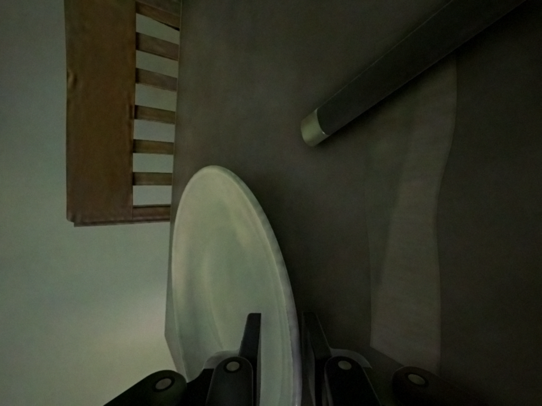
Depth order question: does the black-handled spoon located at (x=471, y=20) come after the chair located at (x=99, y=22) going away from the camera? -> nope
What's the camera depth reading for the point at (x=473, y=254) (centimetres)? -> 6.7
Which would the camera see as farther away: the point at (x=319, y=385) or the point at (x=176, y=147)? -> point at (x=176, y=147)
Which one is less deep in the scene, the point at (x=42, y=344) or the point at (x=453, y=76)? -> point at (x=453, y=76)
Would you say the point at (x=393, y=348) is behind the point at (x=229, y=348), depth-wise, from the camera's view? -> nope
